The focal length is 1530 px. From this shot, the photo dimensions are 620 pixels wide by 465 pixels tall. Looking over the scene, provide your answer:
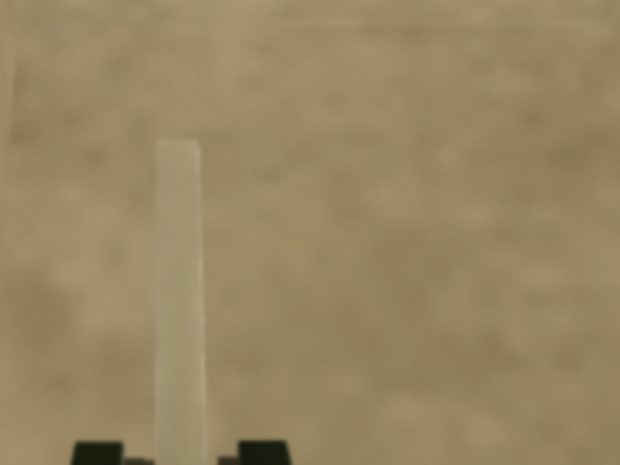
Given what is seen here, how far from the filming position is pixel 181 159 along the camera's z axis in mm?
177

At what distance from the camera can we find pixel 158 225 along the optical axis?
6.70 inches

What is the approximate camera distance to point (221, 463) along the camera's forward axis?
5.80 inches

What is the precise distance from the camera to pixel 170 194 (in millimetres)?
173
